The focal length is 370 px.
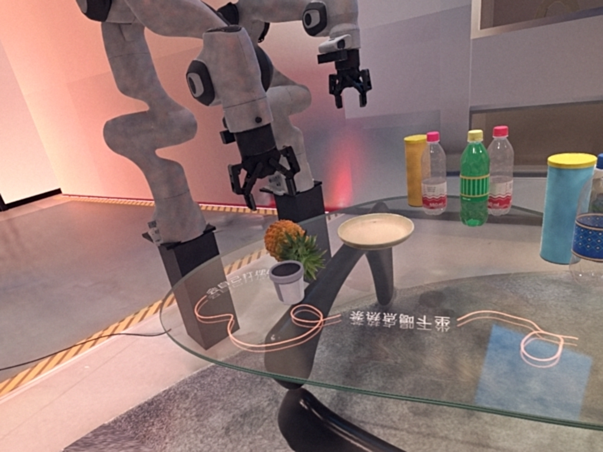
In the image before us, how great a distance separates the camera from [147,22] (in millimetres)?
773

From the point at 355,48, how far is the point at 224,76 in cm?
56.2

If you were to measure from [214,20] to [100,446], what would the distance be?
1.07m

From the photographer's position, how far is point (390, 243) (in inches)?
33.54

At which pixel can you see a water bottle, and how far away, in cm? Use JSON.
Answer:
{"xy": [430, 193], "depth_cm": 98.4}

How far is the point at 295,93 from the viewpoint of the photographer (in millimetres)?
1321

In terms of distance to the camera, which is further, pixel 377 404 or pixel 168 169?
pixel 168 169

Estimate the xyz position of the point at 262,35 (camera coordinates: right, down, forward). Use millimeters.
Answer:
(-149, -727, 1388)

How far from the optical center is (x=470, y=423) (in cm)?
84.2

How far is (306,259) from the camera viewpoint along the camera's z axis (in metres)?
0.76

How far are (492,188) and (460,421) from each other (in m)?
0.56

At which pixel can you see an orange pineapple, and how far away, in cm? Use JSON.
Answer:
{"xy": [288, 245], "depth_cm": 79.5}

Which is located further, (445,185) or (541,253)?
(445,185)

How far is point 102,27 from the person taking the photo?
0.93m

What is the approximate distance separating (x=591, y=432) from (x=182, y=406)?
0.98 metres

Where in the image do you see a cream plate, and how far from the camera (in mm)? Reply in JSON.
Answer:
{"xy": [378, 226], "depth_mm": 991}

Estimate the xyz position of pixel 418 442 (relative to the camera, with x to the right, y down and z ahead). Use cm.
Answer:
(26.2, 48.6, 81.8)

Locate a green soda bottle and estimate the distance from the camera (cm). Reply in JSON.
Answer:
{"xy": [471, 209], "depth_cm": 88.5}

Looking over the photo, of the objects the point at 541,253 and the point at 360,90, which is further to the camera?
the point at 360,90

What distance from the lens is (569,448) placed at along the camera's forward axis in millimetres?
759

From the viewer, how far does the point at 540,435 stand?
0.79 meters
